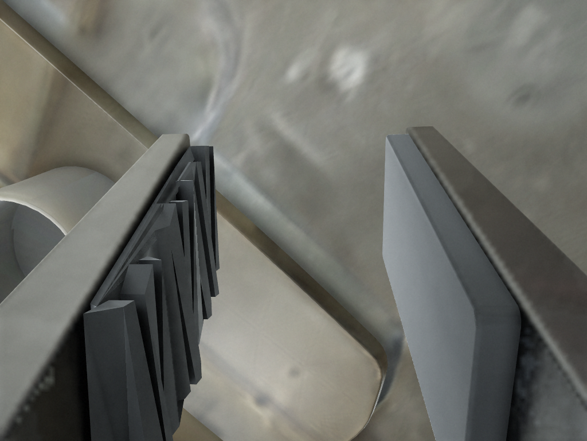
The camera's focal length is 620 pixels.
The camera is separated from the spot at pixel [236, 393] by 21.6 cm.
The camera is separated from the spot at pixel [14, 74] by 18.6 cm.
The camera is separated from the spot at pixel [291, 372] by 21.0 cm.
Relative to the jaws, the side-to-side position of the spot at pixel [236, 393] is 2.1 cm to the left.
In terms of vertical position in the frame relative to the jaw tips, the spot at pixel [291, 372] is further down.
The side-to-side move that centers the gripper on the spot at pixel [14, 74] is 8.6 cm to the left.
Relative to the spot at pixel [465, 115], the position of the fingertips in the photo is lower.
